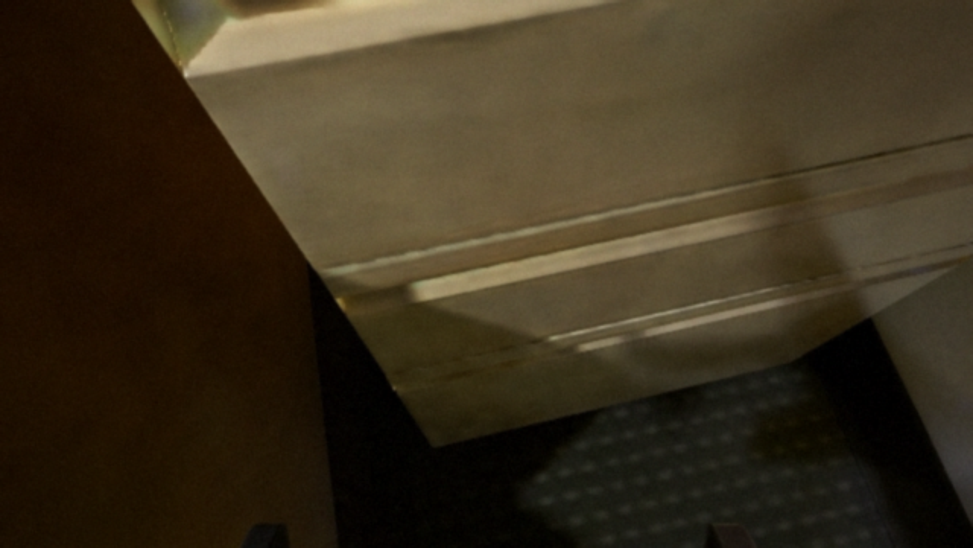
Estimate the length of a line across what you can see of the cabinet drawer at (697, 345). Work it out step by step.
True span ~ 38.1 cm
Edge pixels: (408, 410), (895, 302)
Span in pixels = sqrt((895 - 408)**2 + (410 - 302)**2) = 499 px
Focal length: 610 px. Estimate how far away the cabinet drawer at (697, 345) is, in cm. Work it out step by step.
Distance from the camera = focal length * true span / span in pixels = 610 * 38.1 / 499 = 46.6 cm
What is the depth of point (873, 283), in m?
0.40
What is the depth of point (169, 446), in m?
0.29
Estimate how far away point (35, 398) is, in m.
0.20
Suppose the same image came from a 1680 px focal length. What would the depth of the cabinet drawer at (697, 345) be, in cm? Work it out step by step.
Distance from the camera = focal length * true span / span in pixels = 1680 * 38.1 / 499 = 128.3 cm
